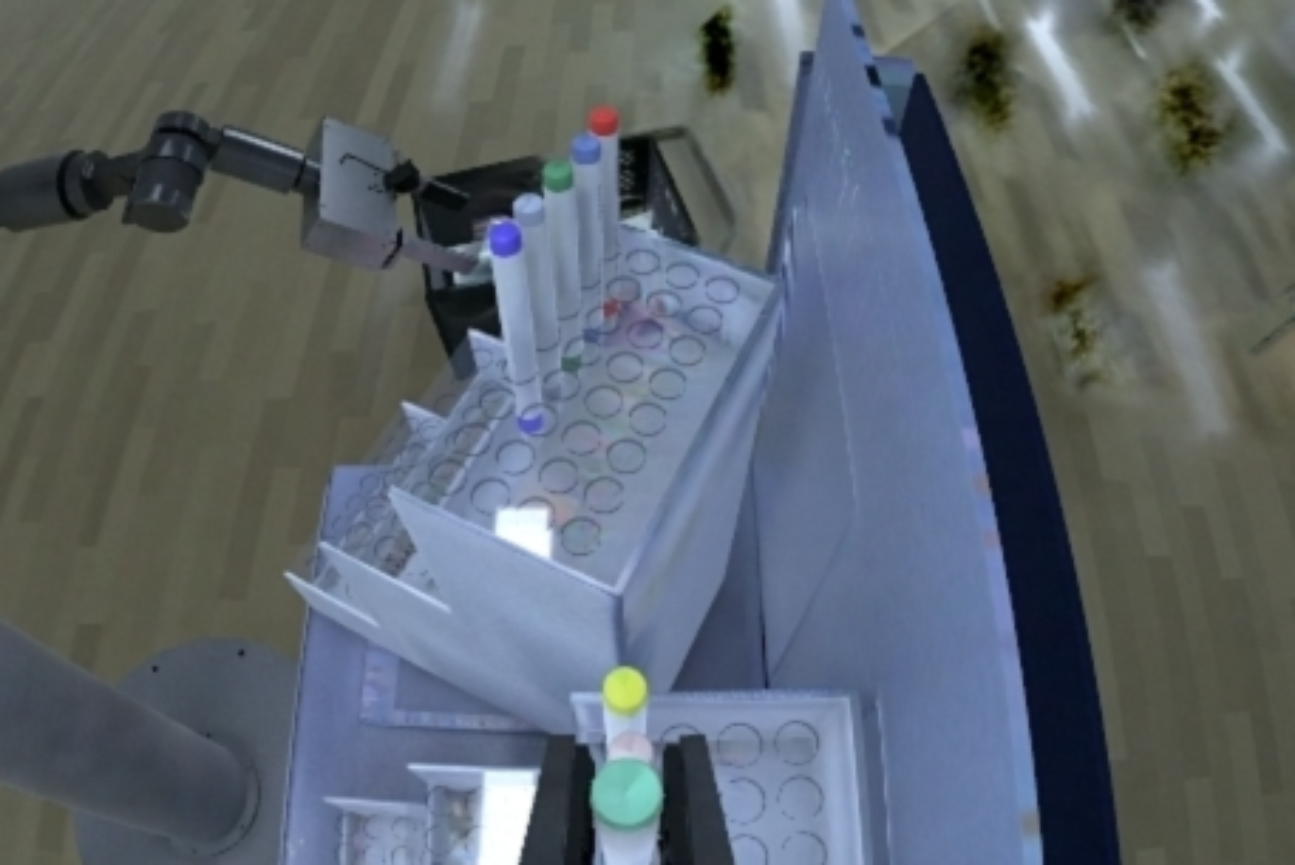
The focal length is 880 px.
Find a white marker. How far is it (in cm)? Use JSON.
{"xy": [633, 792], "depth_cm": 11.7}
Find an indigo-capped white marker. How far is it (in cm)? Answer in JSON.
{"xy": [502, 245], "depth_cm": 25.8}
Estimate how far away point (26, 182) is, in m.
0.661
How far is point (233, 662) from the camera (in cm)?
127.5
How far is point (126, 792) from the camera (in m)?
0.871
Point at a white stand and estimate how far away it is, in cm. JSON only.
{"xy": [607, 545], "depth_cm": 28.5}
